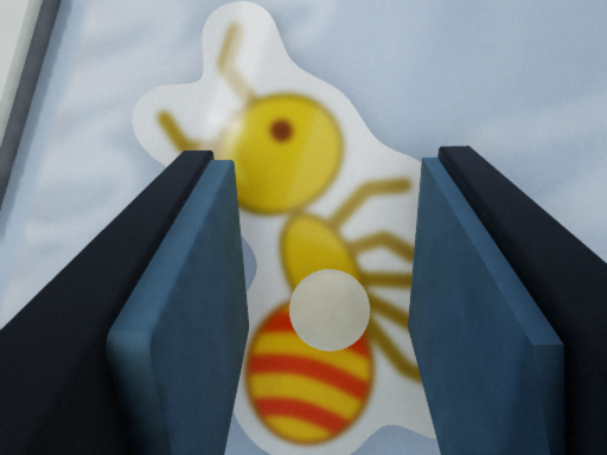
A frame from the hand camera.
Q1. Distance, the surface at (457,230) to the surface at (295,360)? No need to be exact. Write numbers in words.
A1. four centimetres

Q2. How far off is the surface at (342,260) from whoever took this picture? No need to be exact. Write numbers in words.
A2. eight centimetres

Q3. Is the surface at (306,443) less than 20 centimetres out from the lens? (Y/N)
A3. Y

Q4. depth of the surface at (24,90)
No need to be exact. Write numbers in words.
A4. eight centimetres

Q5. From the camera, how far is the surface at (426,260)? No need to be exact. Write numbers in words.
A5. six centimetres

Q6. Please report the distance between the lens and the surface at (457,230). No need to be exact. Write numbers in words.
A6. five centimetres

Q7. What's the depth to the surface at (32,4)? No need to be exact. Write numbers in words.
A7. seven centimetres

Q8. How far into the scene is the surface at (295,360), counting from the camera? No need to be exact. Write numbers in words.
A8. eight centimetres

